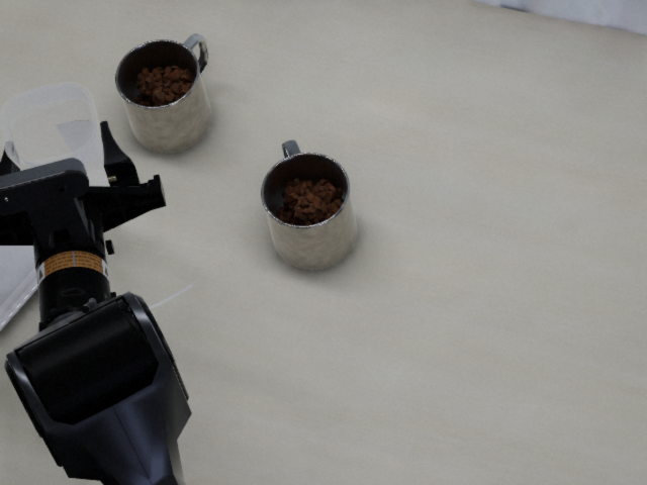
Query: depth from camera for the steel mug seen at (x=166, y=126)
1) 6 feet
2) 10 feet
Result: 1
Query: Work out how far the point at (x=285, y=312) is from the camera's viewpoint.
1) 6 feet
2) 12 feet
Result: 1
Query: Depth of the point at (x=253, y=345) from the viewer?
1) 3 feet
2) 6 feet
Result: 2
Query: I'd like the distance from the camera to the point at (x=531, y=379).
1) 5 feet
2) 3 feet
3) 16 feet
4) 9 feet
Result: 1
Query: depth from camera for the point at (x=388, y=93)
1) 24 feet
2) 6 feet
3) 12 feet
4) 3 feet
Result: 2
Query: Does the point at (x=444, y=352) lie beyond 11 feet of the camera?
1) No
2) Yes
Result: 1
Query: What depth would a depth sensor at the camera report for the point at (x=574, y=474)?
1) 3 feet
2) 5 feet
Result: 2
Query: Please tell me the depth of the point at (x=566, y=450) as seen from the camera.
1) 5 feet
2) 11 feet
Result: 1
